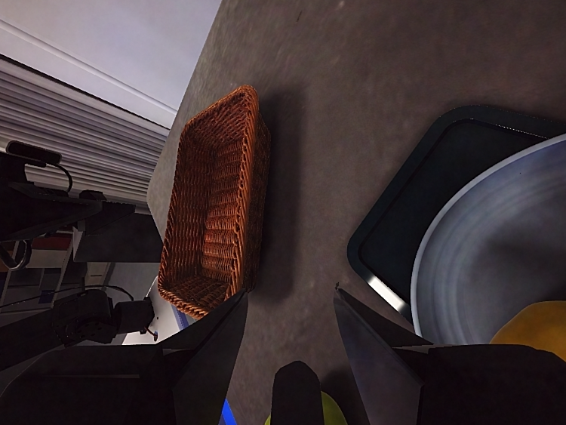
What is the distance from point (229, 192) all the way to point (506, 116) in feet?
1.041

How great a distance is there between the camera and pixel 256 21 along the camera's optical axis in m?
0.421

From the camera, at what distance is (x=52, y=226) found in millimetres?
238

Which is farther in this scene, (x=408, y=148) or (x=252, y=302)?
(x=252, y=302)

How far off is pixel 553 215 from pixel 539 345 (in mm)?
81

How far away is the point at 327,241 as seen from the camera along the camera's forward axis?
0.805ft

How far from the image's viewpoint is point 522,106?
0.523 ft

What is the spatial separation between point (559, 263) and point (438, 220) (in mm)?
63

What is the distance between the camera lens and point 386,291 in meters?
0.190

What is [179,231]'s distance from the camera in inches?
14.91

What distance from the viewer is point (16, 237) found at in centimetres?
22.7

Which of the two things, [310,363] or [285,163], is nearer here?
[310,363]

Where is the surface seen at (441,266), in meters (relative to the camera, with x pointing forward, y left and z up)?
(0.160, -0.111, -0.037)

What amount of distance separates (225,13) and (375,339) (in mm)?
684

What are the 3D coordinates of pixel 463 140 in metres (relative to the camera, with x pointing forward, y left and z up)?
(0.174, -0.139, 0.055)

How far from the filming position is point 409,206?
0.192 m

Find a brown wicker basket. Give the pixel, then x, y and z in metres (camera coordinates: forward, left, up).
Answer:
[242, 240], at (0.246, 0.043, -0.030)

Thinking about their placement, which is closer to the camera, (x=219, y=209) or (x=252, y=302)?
(x=252, y=302)
